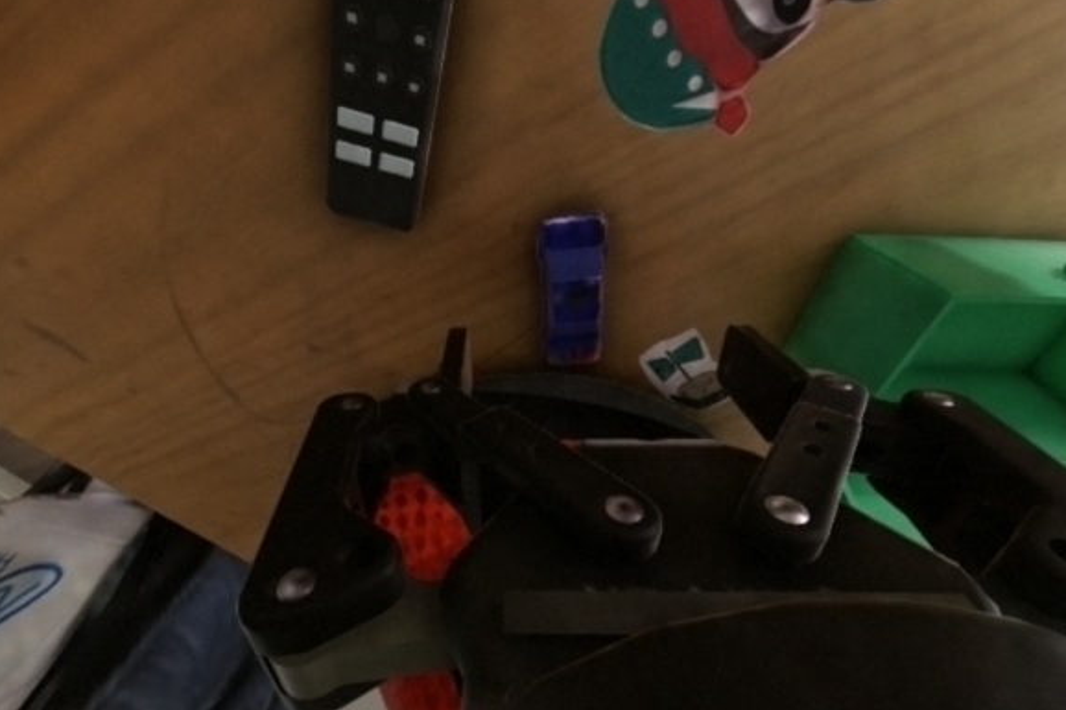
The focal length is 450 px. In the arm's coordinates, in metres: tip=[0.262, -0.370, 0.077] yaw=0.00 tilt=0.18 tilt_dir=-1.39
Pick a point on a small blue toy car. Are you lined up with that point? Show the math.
Small blue toy car: pixel (583, 248)
Spot straight below the gripper: (579, 305)
Offset right in the image ≈ 0.000 m
Offset up in the image ≈ 0.021 m
Image right, in the arm's axes = (cos(yaw), sin(yaw)) = (cos(0.00), sin(0.00)) = (1.000, 0.000)
Image up, in the arm's axes = (-sin(yaw), cos(yaw)) = (0.000, 1.000)
Move = offset right · image right + offset up · image up = 0.000 · (1.000, 0.000) + 0.021 · (0.000, 1.000) = (0.000, 0.021) m
Target = tip + move = (0.262, -0.370) + (0.000, 0.021) = (0.262, -0.349) m
Distance to move = √(0.000² + 0.021²) = 0.021 m
Lined up (within 0.02 m)? 0.021 ≥ 0.02, so no
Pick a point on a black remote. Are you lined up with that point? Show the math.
Black remote: pixel (388, 122)
Spot straight below the gripper: (579, 305)
Offset right in the image ≈ -0.067 m
Offset up in the image ≈ 0.067 m
Image right, in the arm's axes = (cos(yaw), sin(yaw)) = (cos(0.00), sin(0.00)) = (1.000, 0.000)
Image up, in the arm's axes = (-sin(yaw), cos(yaw)) = (0.000, 1.000)
Move = offset right · image right + offset up · image up = -0.067 · (1.000, 0.000) + 0.067 · (0.000, 1.000) = (-0.067, 0.067) m
Target = tip + move = (0.262, -0.370) + (-0.067, 0.067) = (0.195, -0.303) m
Distance to move = √((-0.067)² + 0.067²) = 0.095 m
Lined up (within 0.02 m)? 0.095 ≥ 0.02, so no
